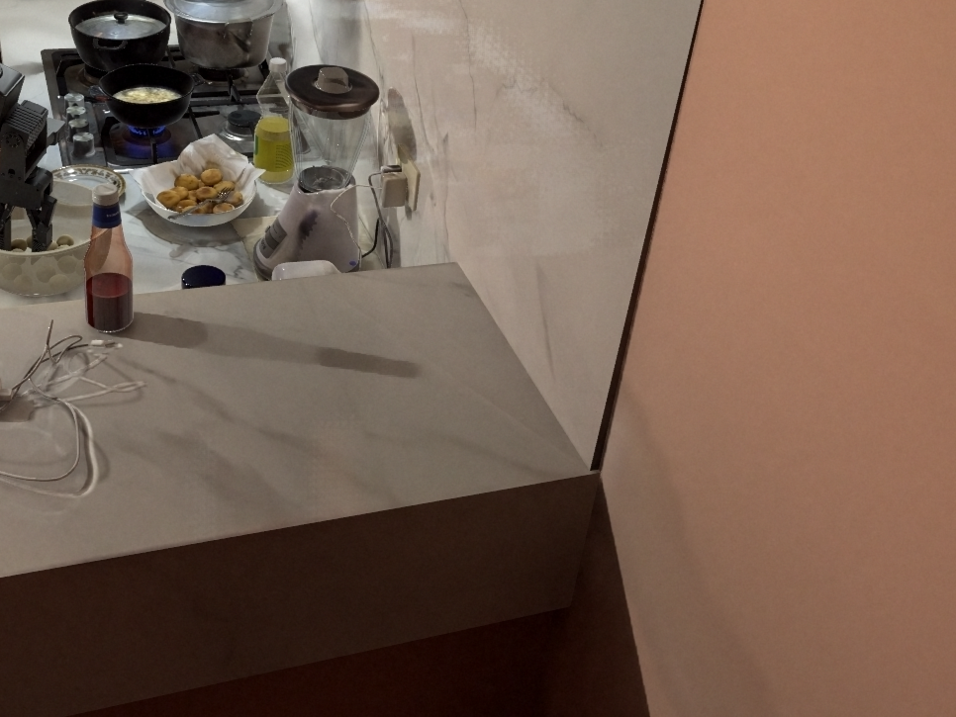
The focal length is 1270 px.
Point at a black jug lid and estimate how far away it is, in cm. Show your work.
Pixel: (333, 83)
Edges: (285, 80), (378, 98)
Apparent size = √((378 - 285)² + (98 - 80)²) = 95 px
Actual size ≈ 15.4 cm
Distance from the camera = focal length × actual size / apparent size = 1270 × 15.4 / 95 = 205.9 cm
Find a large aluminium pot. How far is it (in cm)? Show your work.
Pixel: (201, 40)
Edges: (178, 41), (268, 40)
Apparent size = √((268 - 178)² + (41 - 40)²) = 90 px
Actual size ≈ 19.5 cm
Distance from the camera = focal length × actual size / apparent size = 1270 × 19.5 / 90 = 275.2 cm
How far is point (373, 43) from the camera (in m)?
2.217
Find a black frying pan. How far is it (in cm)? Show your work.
Pixel: (143, 87)
Edges: (94, 85), (188, 104)
Apparent size = √((188 - 94)² + (104 - 85)²) = 96 px
Actual size ≈ 18.4 cm
Distance from the camera = focal length × actual size / apparent size = 1270 × 18.4 / 96 = 243.4 cm
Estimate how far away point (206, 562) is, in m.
1.386
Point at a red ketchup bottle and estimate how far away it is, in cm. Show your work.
Pixel: (101, 312)
Edges: (83, 267), (132, 266)
Apparent size = √((132 - 83)² + (267 - 266)²) = 49 px
Actual size ≈ 6.1 cm
Distance from the camera = focal length × actual size / apparent size = 1270 × 6.1 / 49 = 158.1 cm
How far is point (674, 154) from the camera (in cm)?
130.8
